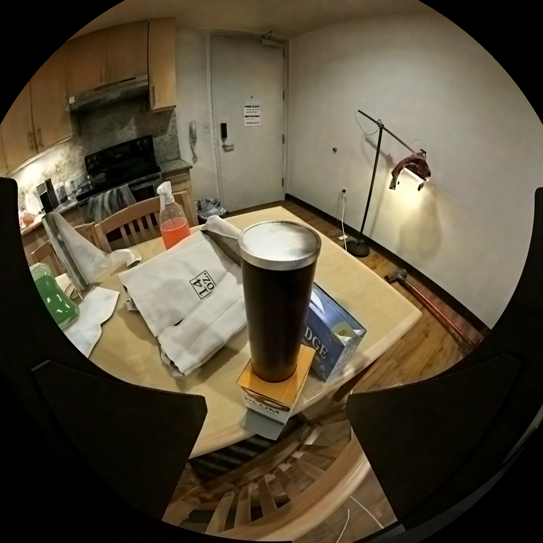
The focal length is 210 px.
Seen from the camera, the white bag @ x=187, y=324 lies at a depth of 38.8 cm.
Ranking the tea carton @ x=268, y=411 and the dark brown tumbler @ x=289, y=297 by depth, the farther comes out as the tea carton.
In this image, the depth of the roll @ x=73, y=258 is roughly 46.2 cm.
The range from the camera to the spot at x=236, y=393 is 32.9 cm.
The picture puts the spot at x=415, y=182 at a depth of 136.9 cm.
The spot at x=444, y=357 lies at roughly 104.4 cm from the camera.
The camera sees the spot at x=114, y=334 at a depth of 40.3 cm.
